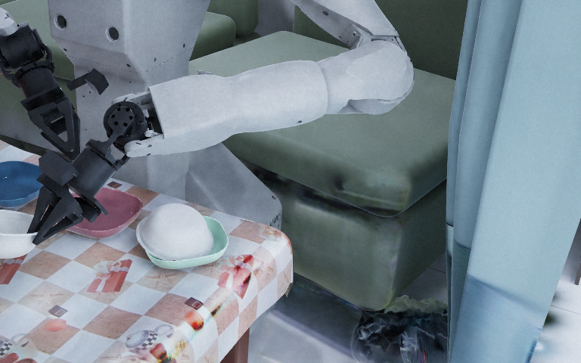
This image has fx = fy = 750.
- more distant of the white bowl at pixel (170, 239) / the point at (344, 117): the point at (344, 117)
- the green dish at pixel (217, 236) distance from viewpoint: 1.33 m
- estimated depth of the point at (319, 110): 1.21 m
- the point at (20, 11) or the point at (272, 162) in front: the point at (272, 162)
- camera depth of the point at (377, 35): 1.27 m
